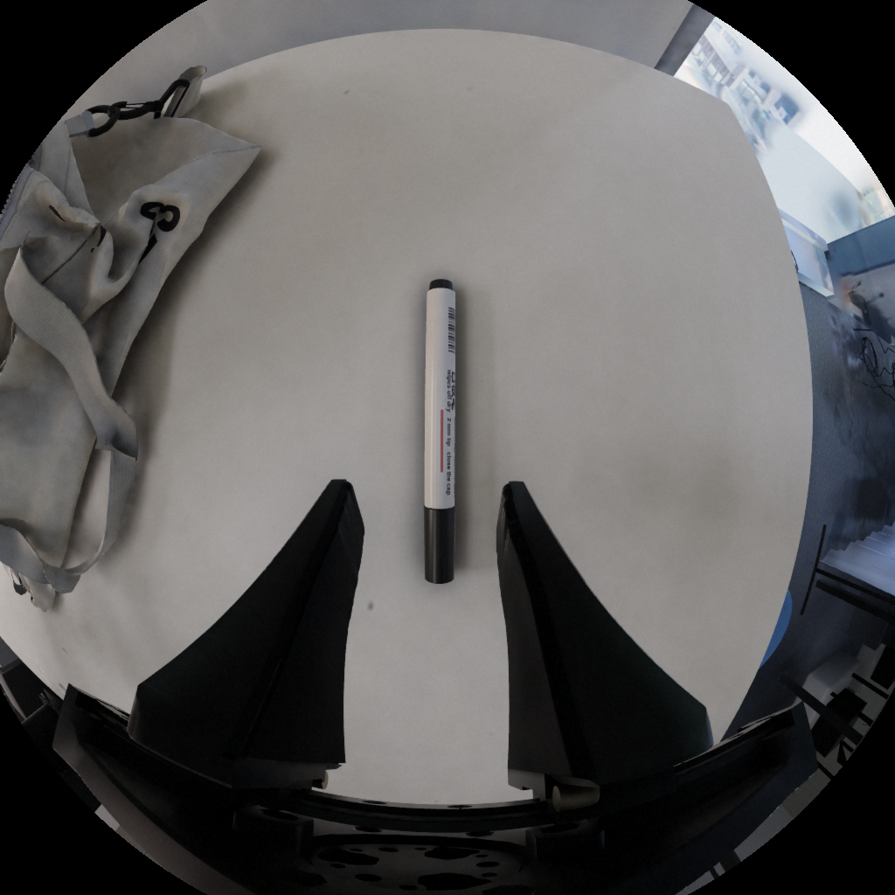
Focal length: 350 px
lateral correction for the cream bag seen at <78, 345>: left
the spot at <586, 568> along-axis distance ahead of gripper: 3 centimetres
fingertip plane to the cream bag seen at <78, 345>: 6 centimetres
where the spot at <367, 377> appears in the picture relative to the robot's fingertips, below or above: above
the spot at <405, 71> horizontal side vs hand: left
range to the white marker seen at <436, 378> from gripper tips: 7 centimetres
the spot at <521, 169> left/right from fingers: right 5 centimetres
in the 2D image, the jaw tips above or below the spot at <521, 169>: below
